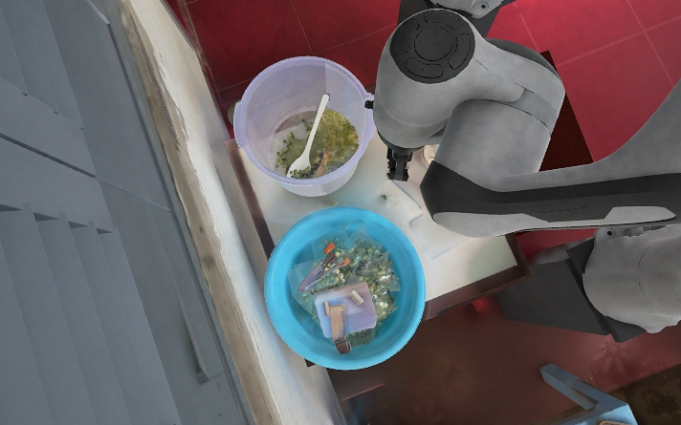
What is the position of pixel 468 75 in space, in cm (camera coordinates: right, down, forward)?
(10.8, -11.5, 43.1)

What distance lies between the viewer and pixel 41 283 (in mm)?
329

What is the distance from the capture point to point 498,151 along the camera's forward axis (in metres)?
0.446

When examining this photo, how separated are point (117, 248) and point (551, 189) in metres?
0.374

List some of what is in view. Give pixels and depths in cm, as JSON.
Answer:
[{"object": "blue wooden stand", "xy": [593, 413], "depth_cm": 97.7}, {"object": "sealed pea bag", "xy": [386, 304], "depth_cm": 81.3}, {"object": "lavender plastic bucket", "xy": [289, 82], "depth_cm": 82.6}, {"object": "grey orange utensil", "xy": [307, 284], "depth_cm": 81.8}]

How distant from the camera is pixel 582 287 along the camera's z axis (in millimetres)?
869

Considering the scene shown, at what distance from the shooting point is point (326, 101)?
0.869m

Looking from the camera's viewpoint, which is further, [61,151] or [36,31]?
[36,31]

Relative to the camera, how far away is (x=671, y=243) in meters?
0.670

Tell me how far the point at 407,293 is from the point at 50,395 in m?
0.587

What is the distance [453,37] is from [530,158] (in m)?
0.126

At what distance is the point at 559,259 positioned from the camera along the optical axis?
0.927m

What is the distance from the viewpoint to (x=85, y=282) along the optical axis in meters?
0.376

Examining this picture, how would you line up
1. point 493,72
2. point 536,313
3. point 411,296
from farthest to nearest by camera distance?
point 536,313, point 411,296, point 493,72

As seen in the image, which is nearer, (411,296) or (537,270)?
(411,296)

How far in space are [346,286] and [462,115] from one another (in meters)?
0.405

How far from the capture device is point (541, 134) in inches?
18.12

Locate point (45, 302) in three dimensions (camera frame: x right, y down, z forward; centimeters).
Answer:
(-19.1, 5.8, 32.6)
